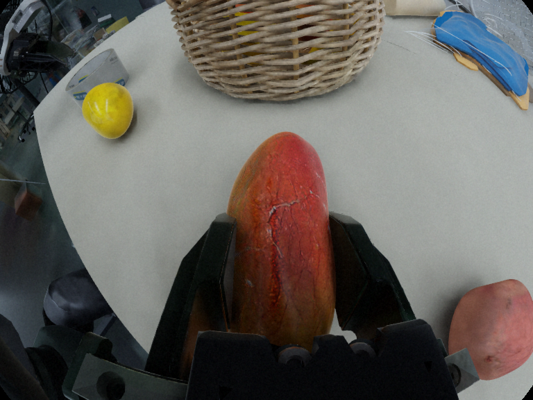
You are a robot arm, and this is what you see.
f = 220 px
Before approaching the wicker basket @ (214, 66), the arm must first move 4.7 centimeters to the left and 7.3 centimeters up.
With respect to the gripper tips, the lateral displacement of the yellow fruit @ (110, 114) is 14.0 centimeters to the left.
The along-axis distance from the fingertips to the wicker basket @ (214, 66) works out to 9.7 centimeters.
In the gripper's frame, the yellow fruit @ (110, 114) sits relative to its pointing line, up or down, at 4.6 centimeters up.
